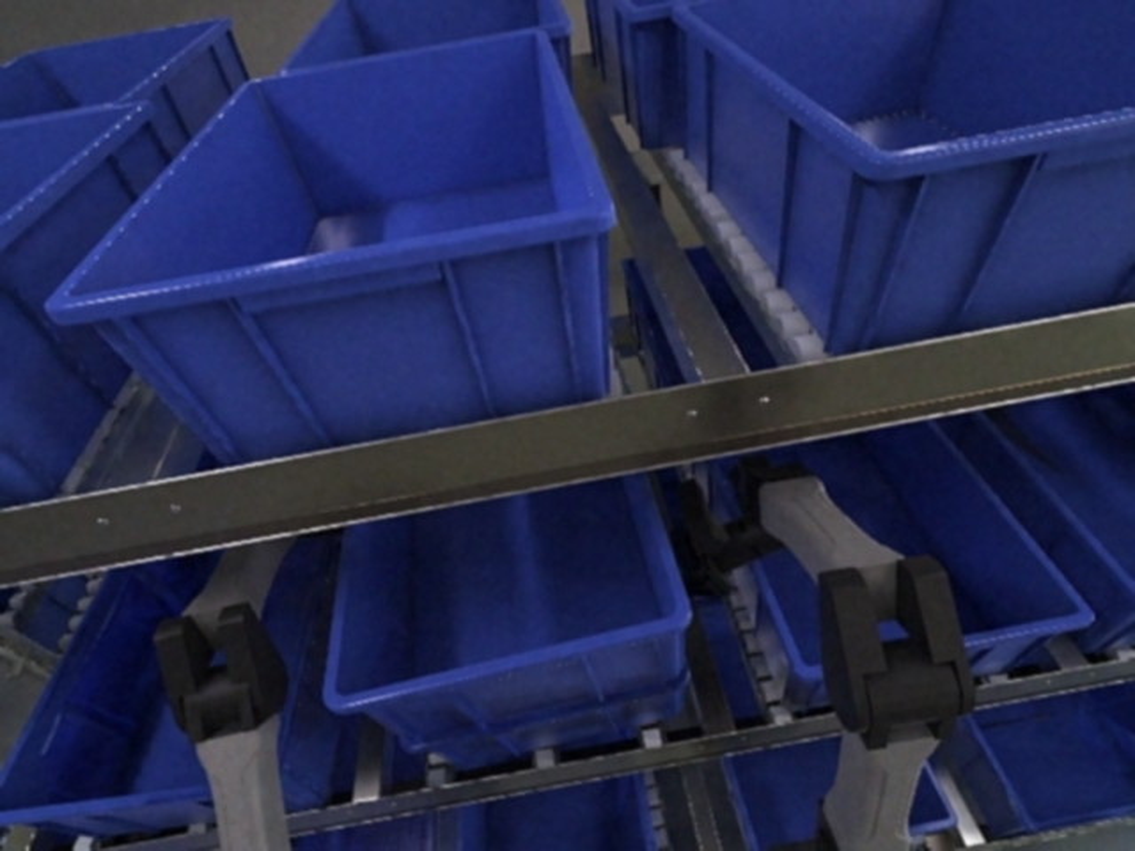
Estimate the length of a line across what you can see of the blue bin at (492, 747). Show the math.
Physical size ~ 32.9 cm
Edges: (436, 755), (684, 687)
Size in pixels = sqrt((684 - 436)**2 + (755 - 687)**2) = 257 px
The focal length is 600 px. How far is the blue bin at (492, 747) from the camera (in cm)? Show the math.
Distance from the camera = focal length * physical size / size in pixels = 600 * 32.9 / 257 = 76.8 cm
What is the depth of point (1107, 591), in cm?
77.5
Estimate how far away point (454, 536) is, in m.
0.918
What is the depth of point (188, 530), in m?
0.514
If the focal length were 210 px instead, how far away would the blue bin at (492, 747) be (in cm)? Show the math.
Distance from the camera = focal length * physical size / size in pixels = 210 * 32.9 / 257 = 26.9 cm
